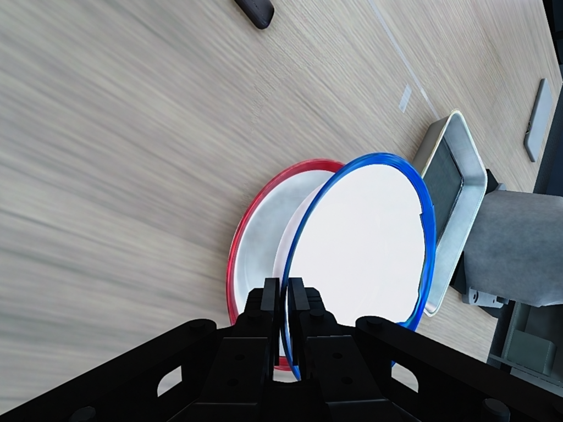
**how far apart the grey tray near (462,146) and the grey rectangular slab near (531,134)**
Best guess: 28.6 centimeters.

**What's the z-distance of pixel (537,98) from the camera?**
Its depth is about 55.2 centimeters.

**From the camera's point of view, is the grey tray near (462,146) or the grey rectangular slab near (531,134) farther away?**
The more distant is the grey rectangular slab.

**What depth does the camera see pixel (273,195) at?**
It's 21.4 centimeters away.

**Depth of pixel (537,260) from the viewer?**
36.8 centimeters.

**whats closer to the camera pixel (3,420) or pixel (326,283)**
Looks like pixel (3,420).

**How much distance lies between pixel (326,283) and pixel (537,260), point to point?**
roughly 31.1 centimeters

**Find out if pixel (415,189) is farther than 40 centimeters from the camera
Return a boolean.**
False

